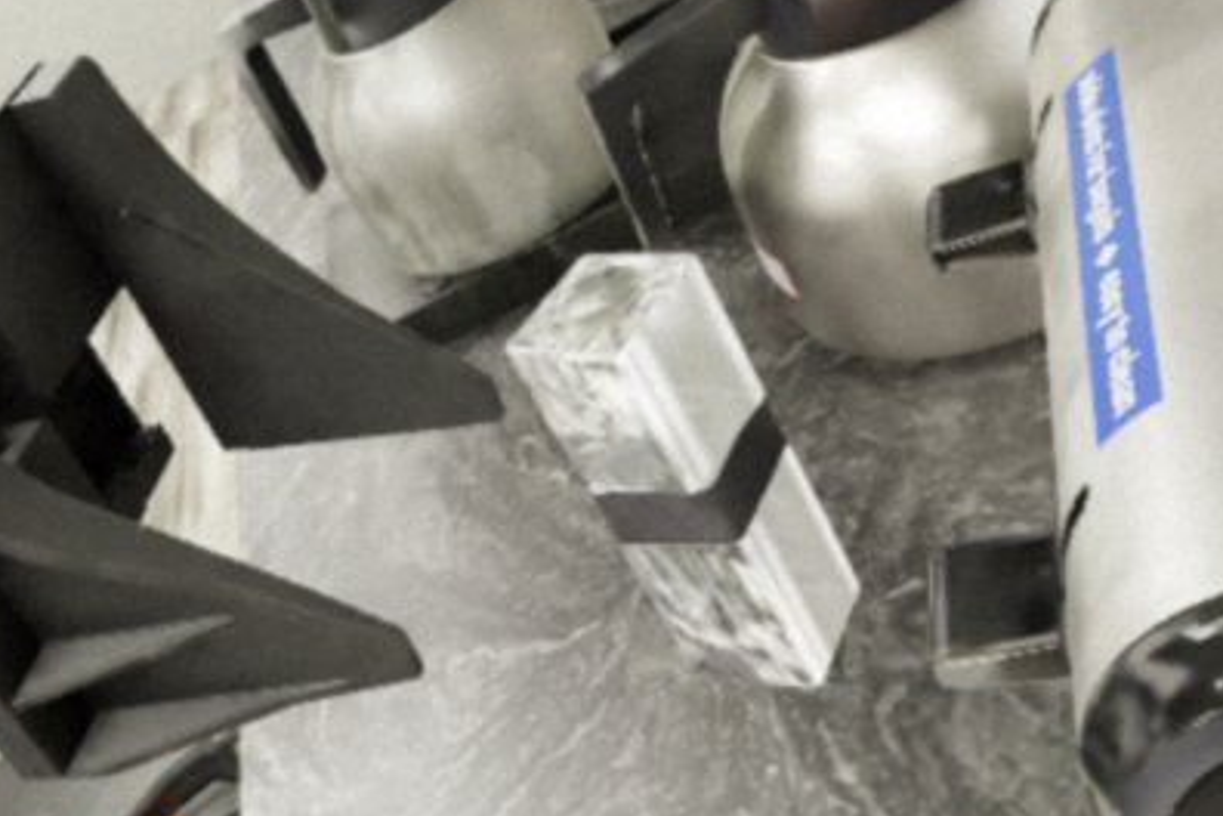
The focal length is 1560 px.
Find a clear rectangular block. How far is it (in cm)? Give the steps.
Pixel: (748, 533)
Endpoints: (658, 607), (827, 522)
Size in pixels = sqrt((827 - 658)^2 + (607 - 522)^2) = 189 px
True size: about 6.2 cm
Depth = focal length * true size / size in pixels = 1560 * 6.2 / 189 = 51.2 cm
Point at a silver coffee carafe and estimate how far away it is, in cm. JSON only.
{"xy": [461, 140], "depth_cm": 77.3}
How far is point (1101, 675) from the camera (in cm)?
25.5
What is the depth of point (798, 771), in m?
0.50
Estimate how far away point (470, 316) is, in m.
0.80
